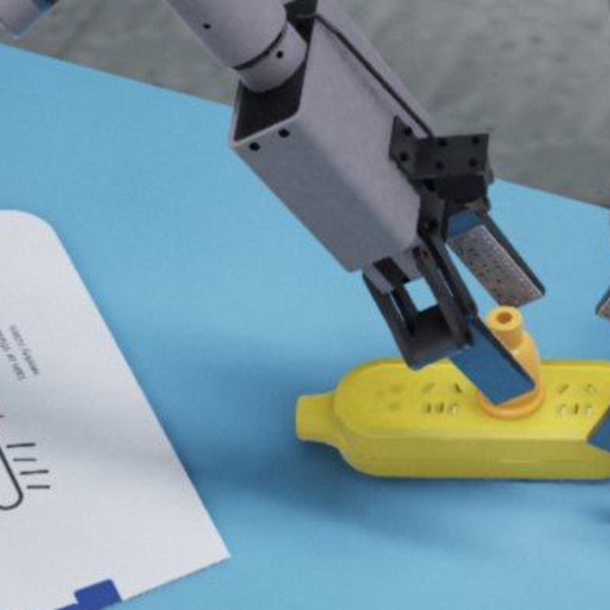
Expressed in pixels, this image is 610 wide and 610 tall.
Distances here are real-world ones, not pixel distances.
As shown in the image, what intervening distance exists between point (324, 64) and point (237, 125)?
0.050 metres

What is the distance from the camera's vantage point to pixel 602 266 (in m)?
2.338

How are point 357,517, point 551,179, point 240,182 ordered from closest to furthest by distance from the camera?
1. point 357,517
2. point 240,182
3. point 551,179

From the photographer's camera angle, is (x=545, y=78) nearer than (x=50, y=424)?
No

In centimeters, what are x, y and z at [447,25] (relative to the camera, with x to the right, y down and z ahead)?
(12.1, -23.7, 382.4)

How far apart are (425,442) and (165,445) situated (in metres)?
0.136

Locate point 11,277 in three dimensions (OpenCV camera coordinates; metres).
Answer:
(-0.153, -0.014, 2.358)

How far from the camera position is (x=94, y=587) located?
7.223ft

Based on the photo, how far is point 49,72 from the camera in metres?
2.494

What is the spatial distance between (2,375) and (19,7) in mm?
341

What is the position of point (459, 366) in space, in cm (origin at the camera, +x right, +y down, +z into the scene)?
(7.4, 2.9, 216.3)

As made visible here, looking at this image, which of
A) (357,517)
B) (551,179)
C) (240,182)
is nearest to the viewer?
(357,517)

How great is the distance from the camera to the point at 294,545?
2.214m

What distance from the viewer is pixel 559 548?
219.5cm

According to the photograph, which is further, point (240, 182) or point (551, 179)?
point (551, 179)

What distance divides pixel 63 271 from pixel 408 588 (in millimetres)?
293

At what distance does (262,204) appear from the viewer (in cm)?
239.8

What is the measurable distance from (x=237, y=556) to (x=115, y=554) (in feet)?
0.195

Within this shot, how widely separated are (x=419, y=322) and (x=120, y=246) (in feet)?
0.942

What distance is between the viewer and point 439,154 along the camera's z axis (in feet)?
6.966

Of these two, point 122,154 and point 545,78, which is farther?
point 545,78

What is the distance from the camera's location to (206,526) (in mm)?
2224

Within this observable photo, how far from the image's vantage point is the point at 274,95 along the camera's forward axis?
2078mm
